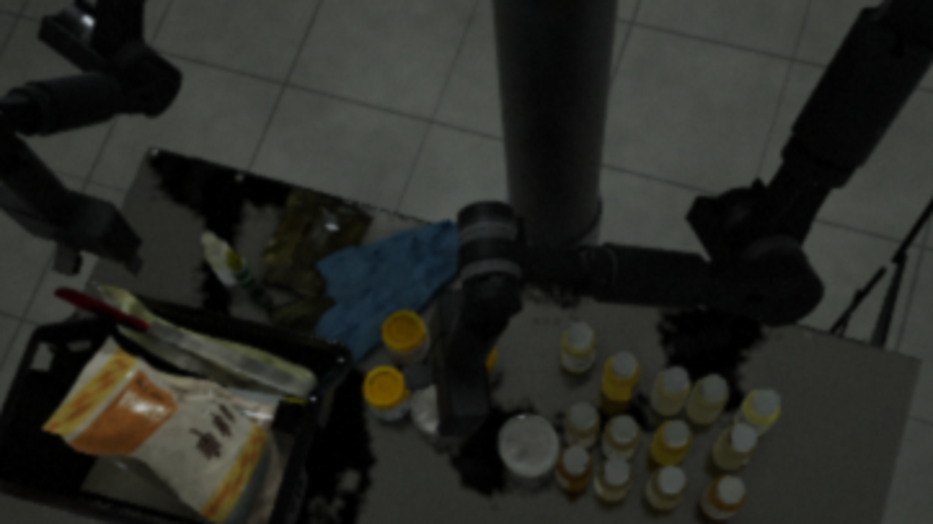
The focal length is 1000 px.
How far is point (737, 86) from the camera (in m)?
2.750
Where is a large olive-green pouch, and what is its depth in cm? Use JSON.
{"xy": [308, 241], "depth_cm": 136.3}
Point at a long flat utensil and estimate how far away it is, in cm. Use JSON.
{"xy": [233, 357], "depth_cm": 123.7}
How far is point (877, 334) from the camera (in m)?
1.331
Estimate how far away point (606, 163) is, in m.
2.733
